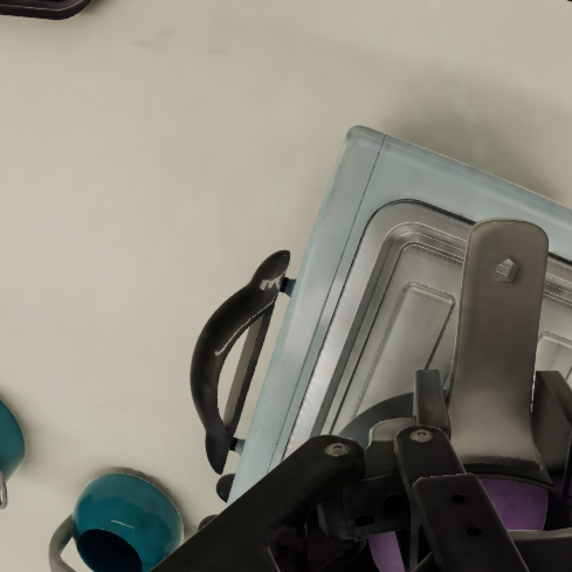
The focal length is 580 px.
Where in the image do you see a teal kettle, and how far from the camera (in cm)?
[130,523], 50.4 cm

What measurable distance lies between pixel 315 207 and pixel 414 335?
0.211m

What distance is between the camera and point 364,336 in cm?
27.2

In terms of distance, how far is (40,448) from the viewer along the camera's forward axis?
57.3cm

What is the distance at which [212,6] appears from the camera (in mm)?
427

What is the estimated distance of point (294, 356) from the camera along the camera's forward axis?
273 millimetres

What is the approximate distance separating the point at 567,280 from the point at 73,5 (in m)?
0.419

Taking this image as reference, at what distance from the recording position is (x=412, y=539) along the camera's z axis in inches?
3.94

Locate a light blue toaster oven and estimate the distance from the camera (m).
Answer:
(374, 172), 0.244 m

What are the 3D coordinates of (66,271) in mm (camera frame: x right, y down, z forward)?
(-205, -14, 510)

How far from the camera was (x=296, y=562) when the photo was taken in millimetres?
99

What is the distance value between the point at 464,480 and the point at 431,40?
1.287ft

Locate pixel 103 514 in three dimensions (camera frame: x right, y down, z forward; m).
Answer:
(-0.181, 0.213, 0.506)

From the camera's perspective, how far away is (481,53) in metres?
0.401

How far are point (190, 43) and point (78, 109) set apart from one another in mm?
114

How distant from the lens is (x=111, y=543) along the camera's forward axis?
587 mm

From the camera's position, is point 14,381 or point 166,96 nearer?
point 166,96
